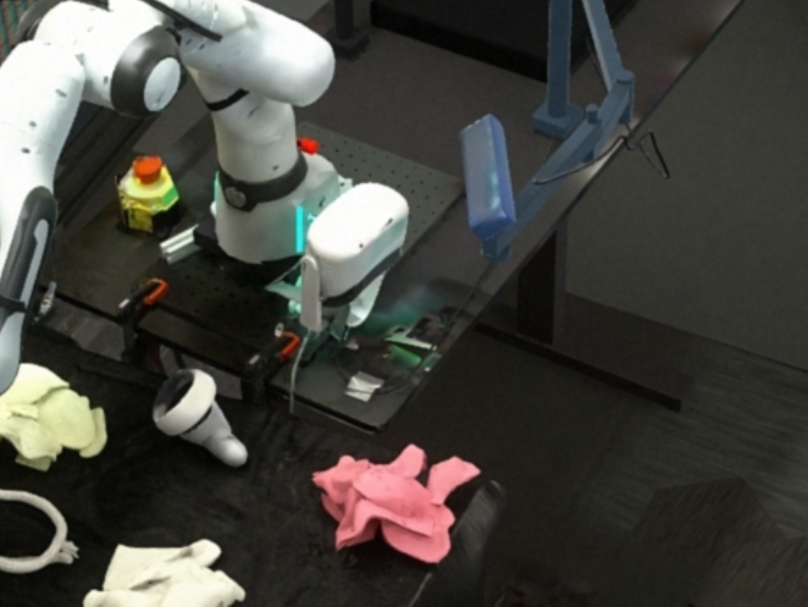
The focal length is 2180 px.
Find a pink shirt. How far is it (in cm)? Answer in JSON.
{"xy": [393, 498], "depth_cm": 271.5}
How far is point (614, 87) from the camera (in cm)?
273.6
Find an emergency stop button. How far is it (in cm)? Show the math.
Pixel: (160, 206)
Edge pixels: (141, 156), (155, 239)
Size in the image = √((155 − 141)² + (239 − 156)²) = 84 px
True size ≈ 12.7 cm
Distance from the camera = focal length × true size ÷ size in the image = 2180 × 12.7 ÷ 84 = 329.6 cm
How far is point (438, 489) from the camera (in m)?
2.76
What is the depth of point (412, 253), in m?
3.19
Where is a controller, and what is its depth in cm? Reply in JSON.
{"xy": [190, 421], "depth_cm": 278.0}
